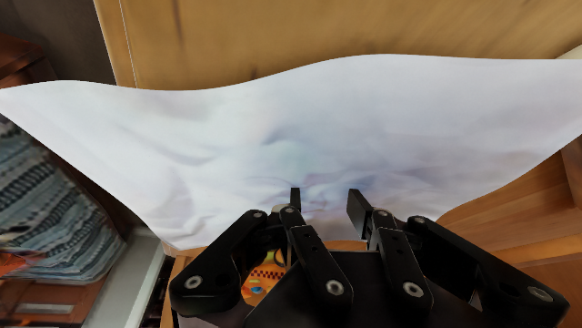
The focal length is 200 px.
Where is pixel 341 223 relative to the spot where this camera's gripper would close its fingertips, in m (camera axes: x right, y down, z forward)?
(0.028, 0.036, 0.051)

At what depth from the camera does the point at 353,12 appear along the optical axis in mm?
71

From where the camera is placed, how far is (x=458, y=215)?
20.3 centimetres

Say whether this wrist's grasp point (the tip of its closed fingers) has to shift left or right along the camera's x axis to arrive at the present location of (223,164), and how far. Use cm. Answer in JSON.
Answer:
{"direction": "left", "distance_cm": 7.0}

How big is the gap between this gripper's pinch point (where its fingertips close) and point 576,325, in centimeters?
36.8

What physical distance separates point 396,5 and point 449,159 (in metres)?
0.084

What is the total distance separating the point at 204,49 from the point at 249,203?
12.8cm

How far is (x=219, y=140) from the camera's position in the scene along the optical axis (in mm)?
104

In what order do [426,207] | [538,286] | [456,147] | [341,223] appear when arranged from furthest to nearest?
1. [341,223]
2. [426,207]
3. [456,147]
4. [538,286]

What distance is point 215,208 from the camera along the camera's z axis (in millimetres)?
188

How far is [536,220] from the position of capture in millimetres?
210

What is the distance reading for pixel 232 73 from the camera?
90 millimetres

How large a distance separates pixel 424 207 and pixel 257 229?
14.4 cm

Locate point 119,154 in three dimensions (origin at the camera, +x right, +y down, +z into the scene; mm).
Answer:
(-112, -6, 131)

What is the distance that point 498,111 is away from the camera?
0.261 feet

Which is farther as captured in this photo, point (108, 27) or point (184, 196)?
point (184, 196)

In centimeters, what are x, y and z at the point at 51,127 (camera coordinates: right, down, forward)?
(-13.8, -2.1, 11.5)

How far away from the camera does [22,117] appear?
0.111m

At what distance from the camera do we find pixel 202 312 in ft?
0.218

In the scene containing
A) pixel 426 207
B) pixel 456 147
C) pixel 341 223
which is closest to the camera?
pixel 456 147

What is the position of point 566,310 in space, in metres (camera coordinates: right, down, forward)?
(0.090, 0.048, 0.066)

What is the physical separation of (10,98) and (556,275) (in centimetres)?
55.1

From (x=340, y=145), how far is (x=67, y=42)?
117.4 cm

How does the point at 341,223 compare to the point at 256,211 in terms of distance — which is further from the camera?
the point at 341,223

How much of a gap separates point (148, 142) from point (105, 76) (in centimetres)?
110.1

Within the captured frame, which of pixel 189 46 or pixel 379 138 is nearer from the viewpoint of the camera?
pixel 189 46

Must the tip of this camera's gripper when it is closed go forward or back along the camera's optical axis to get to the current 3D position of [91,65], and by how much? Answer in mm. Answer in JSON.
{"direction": "forward", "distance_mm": 661}
